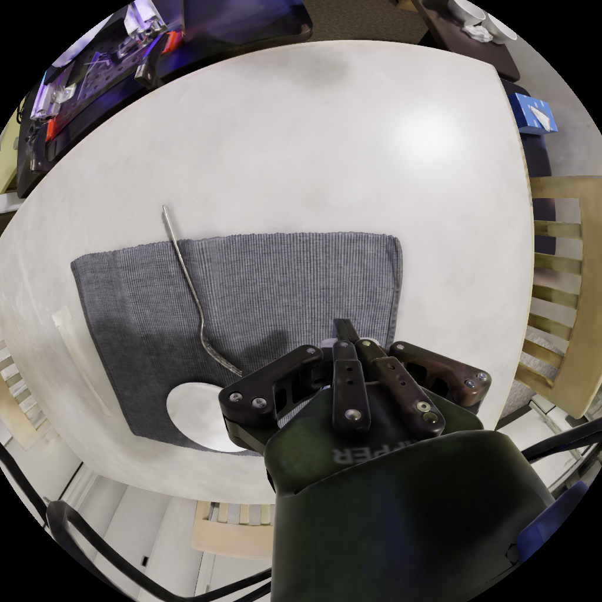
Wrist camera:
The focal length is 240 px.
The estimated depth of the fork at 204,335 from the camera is 9.3 in.
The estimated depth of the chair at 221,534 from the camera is 14.7 in.
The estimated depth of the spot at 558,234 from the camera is 8.2 in.
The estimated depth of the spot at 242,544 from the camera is 13.8 in.
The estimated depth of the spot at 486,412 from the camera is 12.2 in.
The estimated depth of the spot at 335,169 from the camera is 7.8 in.
